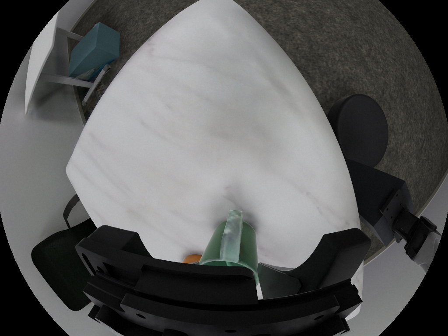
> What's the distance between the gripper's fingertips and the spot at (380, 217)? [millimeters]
369 millimeters
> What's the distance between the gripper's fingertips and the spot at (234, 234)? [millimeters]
44 millimeters
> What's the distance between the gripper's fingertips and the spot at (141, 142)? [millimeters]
259 millimeters
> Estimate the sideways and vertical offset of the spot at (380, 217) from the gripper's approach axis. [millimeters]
355 millimeters right, 39 millimeters down
